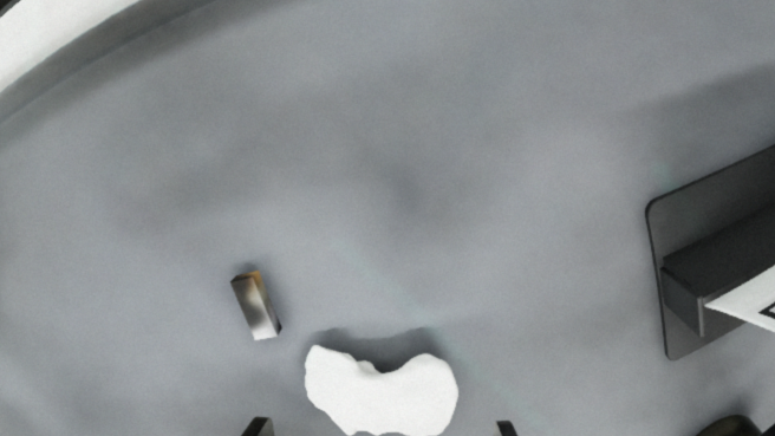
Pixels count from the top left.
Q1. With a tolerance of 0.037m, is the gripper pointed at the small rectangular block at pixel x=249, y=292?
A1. no

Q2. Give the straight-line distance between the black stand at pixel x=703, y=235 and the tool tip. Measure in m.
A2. 0.180m

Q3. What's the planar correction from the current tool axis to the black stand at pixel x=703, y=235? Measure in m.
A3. right by 0.161m and up by 0.076m

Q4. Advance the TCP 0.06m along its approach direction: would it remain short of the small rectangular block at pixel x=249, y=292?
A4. no

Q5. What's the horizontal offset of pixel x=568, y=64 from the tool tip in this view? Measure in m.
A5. right by 0.079m

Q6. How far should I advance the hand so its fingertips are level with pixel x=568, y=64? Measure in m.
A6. 0.015m

